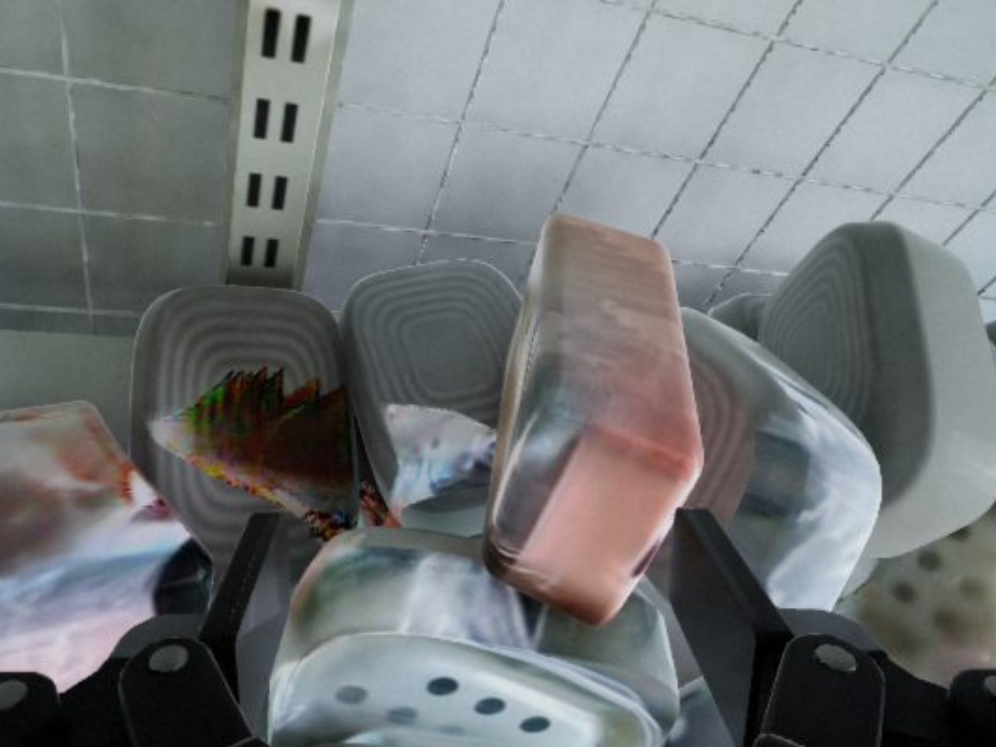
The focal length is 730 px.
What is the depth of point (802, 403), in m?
0.231
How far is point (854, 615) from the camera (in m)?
0.341
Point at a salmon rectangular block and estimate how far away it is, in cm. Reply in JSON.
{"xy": [596, 489], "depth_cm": 19.0}
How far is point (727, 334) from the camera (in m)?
0.277
